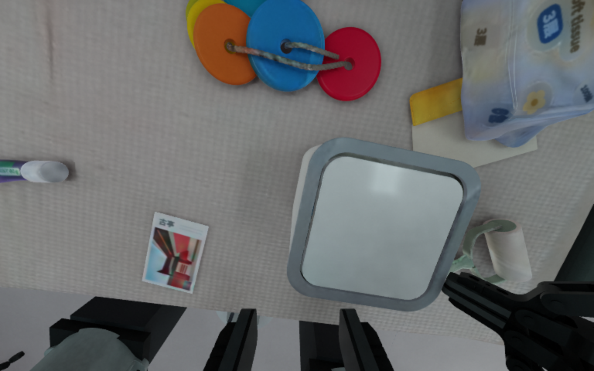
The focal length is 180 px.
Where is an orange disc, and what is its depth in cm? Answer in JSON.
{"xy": [213, 27], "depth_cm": 22.7}
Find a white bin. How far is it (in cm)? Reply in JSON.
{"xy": [361, 253], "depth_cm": 15.3}
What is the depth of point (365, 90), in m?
0.269
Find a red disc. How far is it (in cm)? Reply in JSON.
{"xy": [351, 82], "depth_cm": 26.6}
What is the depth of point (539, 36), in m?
0.198
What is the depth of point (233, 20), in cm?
23.0
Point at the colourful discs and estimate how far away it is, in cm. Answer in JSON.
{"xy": [285, 59], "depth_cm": 23.4}
